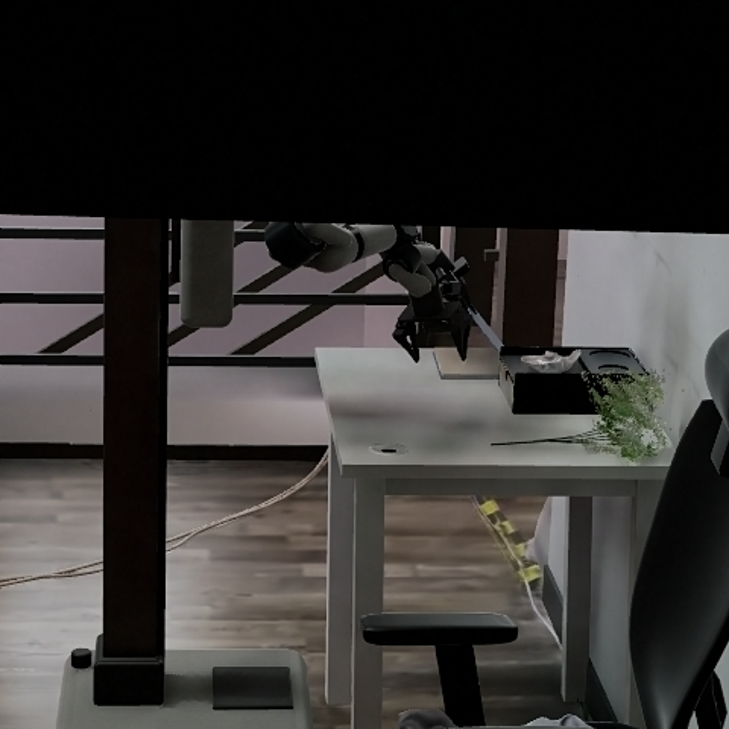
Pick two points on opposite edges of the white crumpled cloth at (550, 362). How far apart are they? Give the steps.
Actual span ~ 9.6 cm
Edge pixels: (524, 362), (573, 362)
Apparent span = 573 - 524 = 49 px
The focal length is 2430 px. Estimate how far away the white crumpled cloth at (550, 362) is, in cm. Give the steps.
Distance from the camera = focal length * actual span / apparent span = 2430 * 9.6 / 49 = 476.1 cm
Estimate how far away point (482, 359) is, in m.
4.825
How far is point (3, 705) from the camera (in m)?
4.970
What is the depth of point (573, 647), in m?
5.085
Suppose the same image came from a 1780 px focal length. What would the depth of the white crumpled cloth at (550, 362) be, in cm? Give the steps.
Distance from the camera = focal length * actual span / apparent span = 1780 * 9.6 / 49 = 348.7 cm
